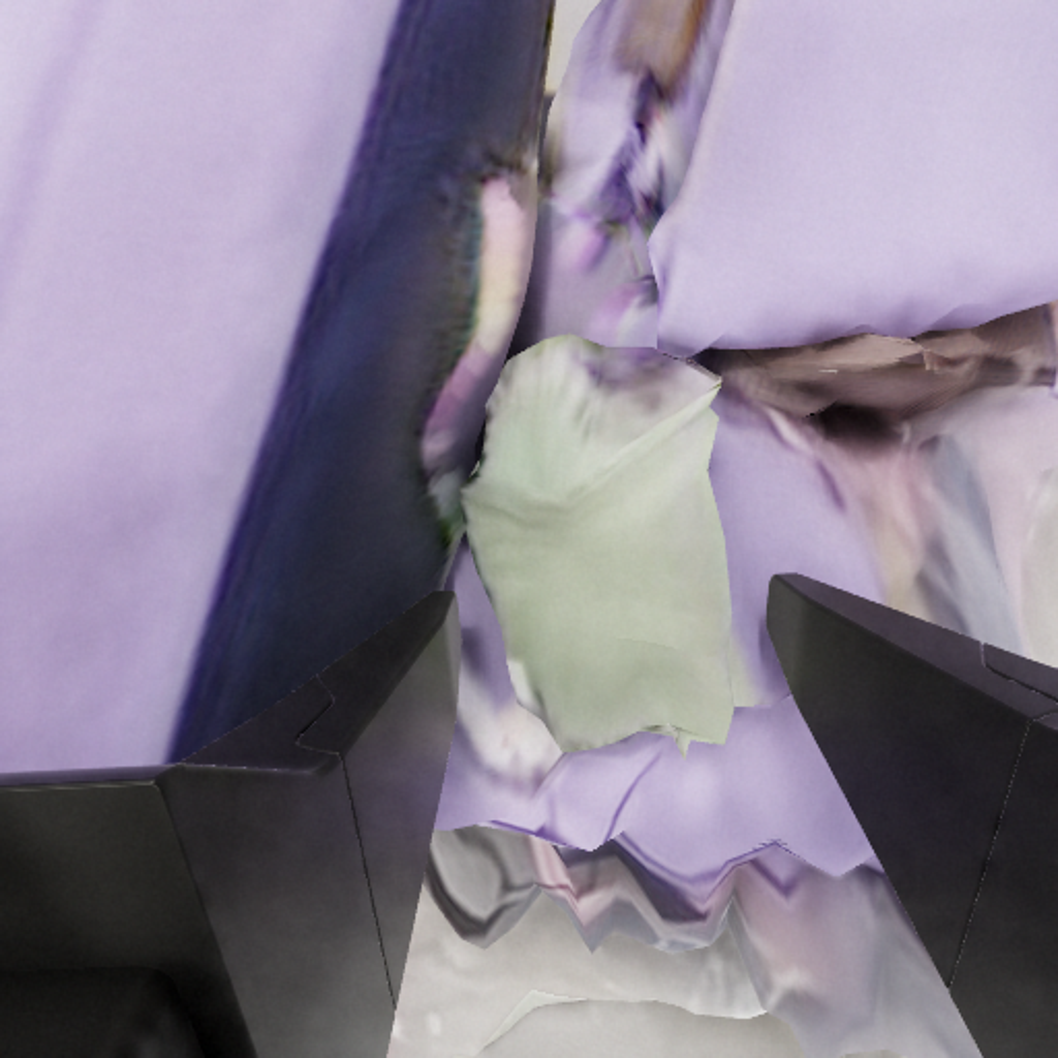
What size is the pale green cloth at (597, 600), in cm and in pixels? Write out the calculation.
Actual span: about 7.2 cm
Opposite edges: (585, 339), (604, 745)
Span in pixels = sqrt((604 - 585)^2 + (745 - 339)^2) = 406 px
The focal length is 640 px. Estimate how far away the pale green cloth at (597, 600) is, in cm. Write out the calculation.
Distance = focal length * actual span / span in pixels = 640 * 7.2 / 406 = 11.3 cm
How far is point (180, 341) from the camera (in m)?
0.08
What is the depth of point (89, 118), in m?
0.07
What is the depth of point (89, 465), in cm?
7.5
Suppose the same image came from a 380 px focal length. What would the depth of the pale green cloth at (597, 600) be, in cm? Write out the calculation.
Distance = focal length * actual span / span in pixels = 380 * 7.2 / 406 = 6.7 cm
